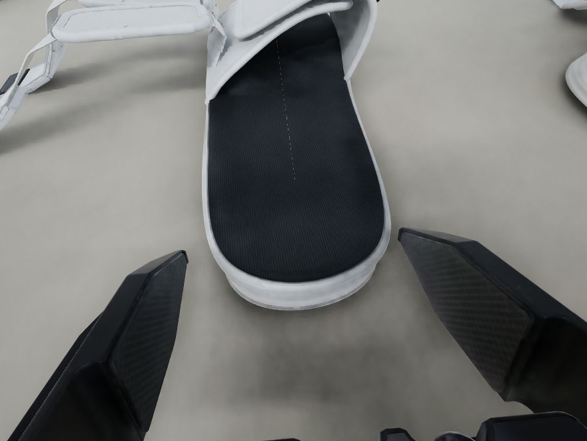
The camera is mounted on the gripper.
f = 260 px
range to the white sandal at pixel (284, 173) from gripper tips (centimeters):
3.2
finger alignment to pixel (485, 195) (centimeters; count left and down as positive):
[-10.5, -0.1]
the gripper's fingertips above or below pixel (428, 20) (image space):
below
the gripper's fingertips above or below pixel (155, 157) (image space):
below
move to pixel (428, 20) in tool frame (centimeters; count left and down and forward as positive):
[-15.1, -11.0, 20.2]
